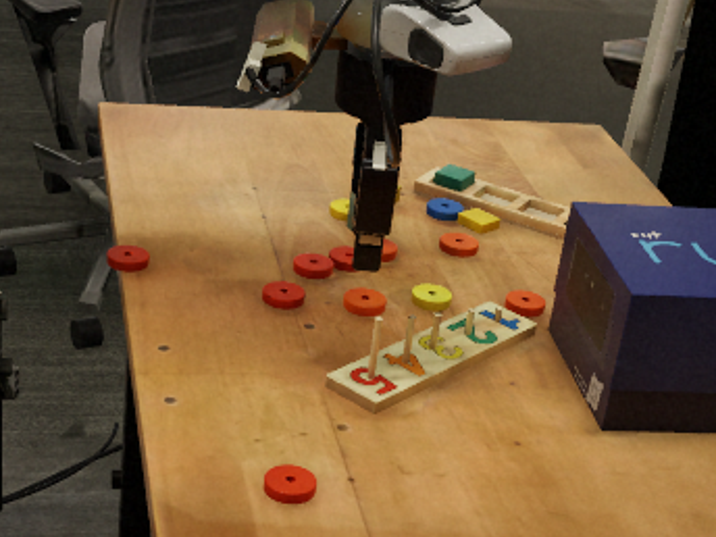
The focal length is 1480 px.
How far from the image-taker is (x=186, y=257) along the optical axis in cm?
134.6

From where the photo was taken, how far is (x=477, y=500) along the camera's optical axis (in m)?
1.046

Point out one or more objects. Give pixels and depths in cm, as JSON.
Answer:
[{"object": "numbered peg board", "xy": [425, 365], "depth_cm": 119.2}, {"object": "wooden board", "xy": [544, 213], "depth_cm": 152.5}, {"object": "blue box", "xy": [631, 317], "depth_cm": 110.7}]

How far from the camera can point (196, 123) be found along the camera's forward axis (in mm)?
1648

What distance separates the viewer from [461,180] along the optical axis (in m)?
1.523

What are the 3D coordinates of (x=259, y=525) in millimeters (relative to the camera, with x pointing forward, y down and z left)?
(989, 173, 66)

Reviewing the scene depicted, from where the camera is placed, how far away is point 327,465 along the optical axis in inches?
41.92

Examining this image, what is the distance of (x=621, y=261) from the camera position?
1149 mm

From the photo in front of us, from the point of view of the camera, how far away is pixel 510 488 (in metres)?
1.066

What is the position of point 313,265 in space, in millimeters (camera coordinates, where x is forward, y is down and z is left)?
(1338, -2, 40)

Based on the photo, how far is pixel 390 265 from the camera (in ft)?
4.529
